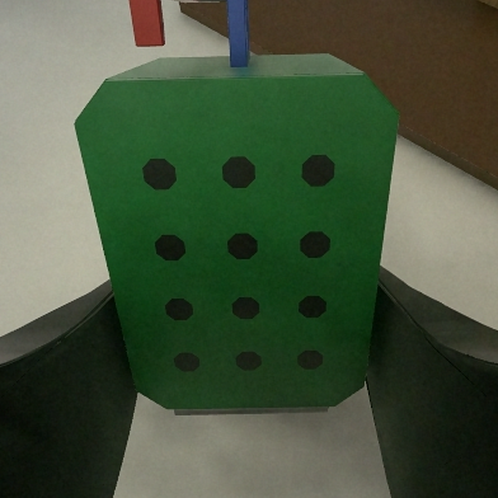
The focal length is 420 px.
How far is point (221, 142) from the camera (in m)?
0.09
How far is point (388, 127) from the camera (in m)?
0.09
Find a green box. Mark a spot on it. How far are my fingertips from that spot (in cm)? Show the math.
Where the fingertips would meet: at (250, 250), depth ≈ 14.4 cm
Green box: at (193, 174), depth ≈ 9.0 cm
Ahead = object depth − fingertip depth = 9.0 − 14.4 = -5.4 cm
Right of the fingertips ≈ -1.1 cm
Down from the fingertips ≈ -1.7 cm
Distance = √(ahead² + right² + down²) = √((-5.4)² + (-1.1)² + (-1.7)²) = 5.8 cm
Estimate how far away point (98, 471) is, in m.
0.11
